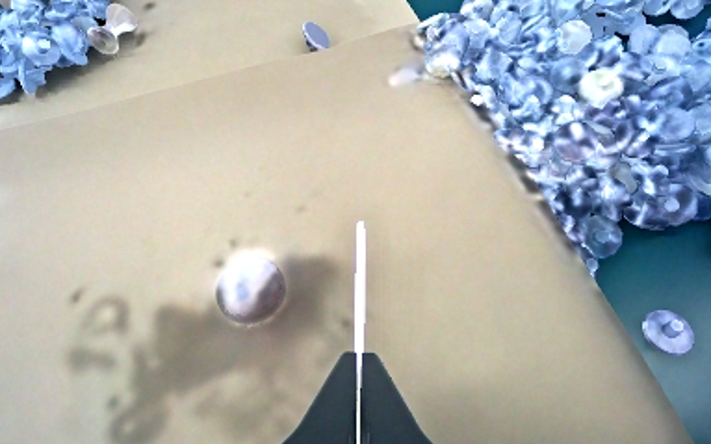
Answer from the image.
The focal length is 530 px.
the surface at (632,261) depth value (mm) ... 177
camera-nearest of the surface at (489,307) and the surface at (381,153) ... surface at (489,307)
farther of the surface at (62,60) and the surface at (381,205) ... surface at (62,60)
